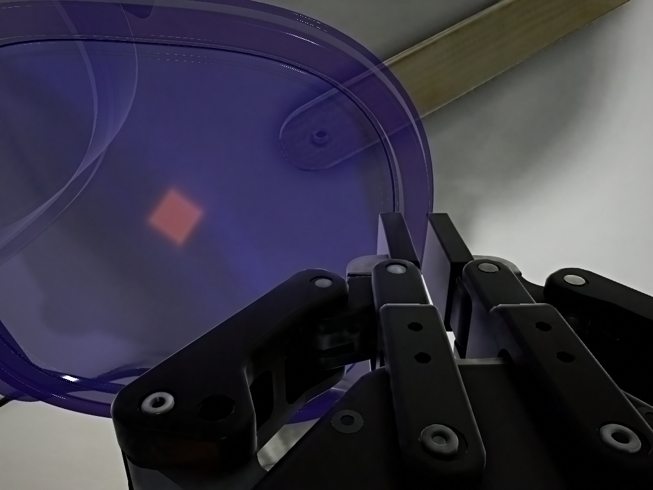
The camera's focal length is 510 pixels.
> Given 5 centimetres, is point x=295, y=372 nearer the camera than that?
No.
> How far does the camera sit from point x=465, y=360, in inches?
3.9 inches.
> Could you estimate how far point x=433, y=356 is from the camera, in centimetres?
8.7 centimetres.
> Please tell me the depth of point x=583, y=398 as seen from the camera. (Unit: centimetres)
7.8 centimetres.
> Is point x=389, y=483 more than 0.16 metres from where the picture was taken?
No.
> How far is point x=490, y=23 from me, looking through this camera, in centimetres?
19.6 centimetres.
